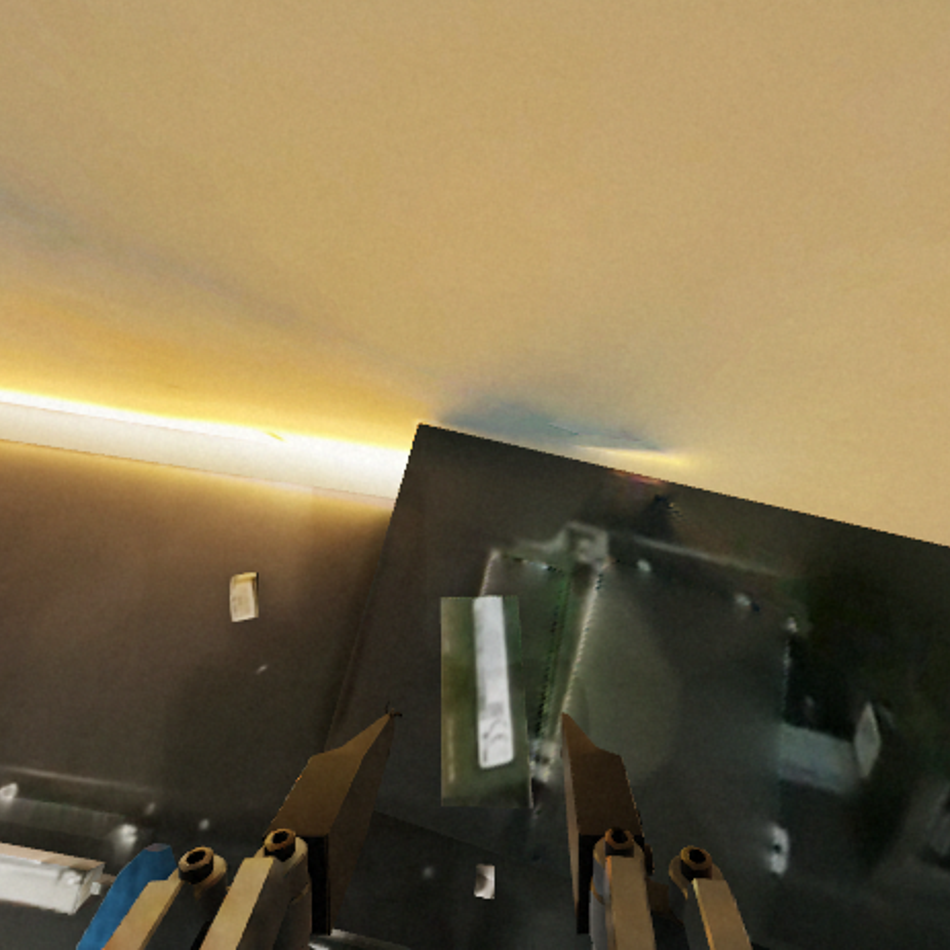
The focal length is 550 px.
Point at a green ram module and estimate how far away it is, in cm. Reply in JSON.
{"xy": [489, 704], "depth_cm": 18.2}
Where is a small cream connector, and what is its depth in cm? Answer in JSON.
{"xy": [243, 610], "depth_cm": 23.0}
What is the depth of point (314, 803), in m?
0.114
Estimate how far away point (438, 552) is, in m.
0.206
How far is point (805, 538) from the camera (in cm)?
20.4
